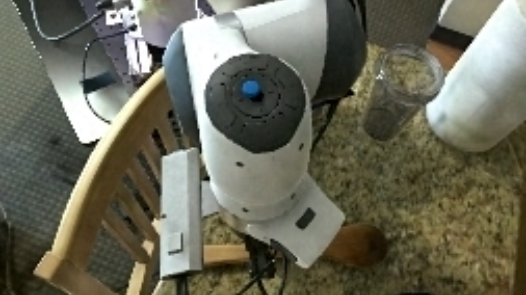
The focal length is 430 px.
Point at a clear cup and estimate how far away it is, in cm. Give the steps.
Pixel: (389, 113)
Edges: (361, 121), (432, 54)
Span in pixels = √((432 − 361)² + (121 − 54)²) = 98 px
Physical span ≈ 16.0 cm
Depth = focal length × physical span ÷ span in pixels = 430 × 16.0 ÷ 98 = 70.2 cm
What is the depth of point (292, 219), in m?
0.398
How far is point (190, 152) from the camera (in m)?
0.459
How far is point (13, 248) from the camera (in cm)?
153.0
